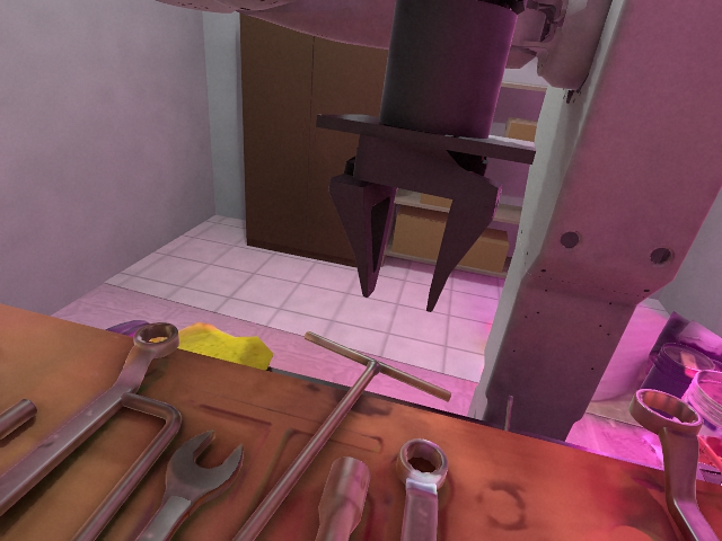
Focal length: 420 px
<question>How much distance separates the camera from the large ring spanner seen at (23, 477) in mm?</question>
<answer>203 millimeters</answer>
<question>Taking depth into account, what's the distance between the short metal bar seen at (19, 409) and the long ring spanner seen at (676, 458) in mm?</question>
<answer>373 millimeters</answer>
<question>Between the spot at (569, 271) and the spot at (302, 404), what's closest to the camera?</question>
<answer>the spot at (302, 404)</answer>
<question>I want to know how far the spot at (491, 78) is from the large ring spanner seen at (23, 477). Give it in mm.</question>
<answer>290 millimeters</answer>
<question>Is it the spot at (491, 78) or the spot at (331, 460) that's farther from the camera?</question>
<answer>the spot at (331, 460)</answer>
